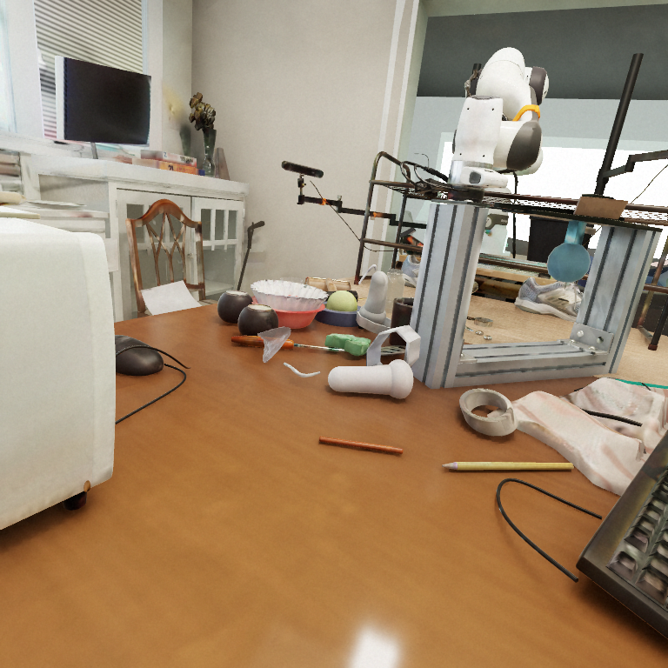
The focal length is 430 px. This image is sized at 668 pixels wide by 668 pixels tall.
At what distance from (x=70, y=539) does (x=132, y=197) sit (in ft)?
6.61

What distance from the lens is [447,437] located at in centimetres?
49.3

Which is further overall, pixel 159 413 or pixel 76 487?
pixel 159 413

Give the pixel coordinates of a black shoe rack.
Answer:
(407, 190)

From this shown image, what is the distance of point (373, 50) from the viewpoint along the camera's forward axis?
2.31 meters

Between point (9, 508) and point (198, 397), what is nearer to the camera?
point (9, 508)

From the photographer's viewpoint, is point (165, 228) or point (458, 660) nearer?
point (458, 660)

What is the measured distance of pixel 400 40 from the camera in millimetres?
2248

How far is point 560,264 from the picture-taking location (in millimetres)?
713

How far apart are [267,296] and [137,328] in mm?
228

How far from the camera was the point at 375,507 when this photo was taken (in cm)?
36.4

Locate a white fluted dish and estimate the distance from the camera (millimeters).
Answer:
(262, 290), 881 millimeters

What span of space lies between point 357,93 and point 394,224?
0.98 meters

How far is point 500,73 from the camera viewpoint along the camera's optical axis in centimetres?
103.2

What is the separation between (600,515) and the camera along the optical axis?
1.280 ft

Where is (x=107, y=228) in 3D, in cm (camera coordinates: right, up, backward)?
(-102.1, 47.6, -191.9)

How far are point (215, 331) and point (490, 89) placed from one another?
35.02 inches

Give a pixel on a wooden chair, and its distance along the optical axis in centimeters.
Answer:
(150, 213), 193.4 centimeters

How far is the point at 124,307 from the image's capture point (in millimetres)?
2072

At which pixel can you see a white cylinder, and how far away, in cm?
(362, 377), 56.6 cm

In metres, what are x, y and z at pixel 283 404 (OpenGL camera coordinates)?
(-0.062, -0.086, -0.525)
